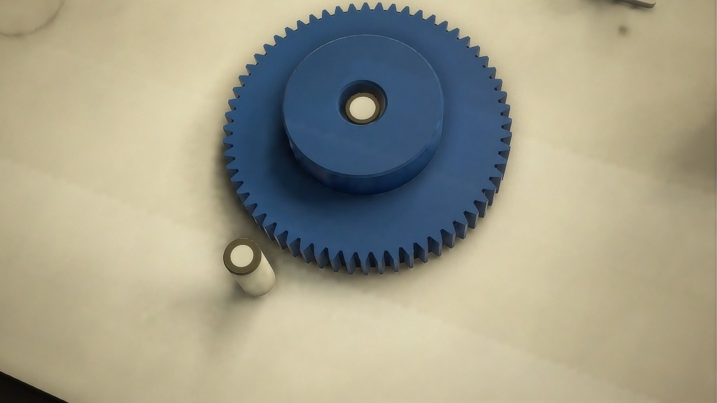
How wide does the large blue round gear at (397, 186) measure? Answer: approximately 6.3 cm
